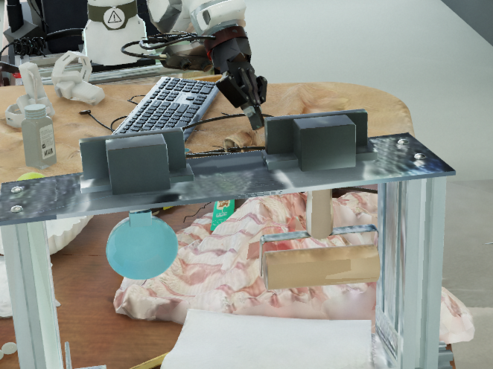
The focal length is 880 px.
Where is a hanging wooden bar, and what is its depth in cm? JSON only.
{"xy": [278, 271], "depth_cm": 88.0}
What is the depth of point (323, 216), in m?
0.86
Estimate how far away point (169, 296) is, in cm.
113.2
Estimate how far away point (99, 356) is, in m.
1.04
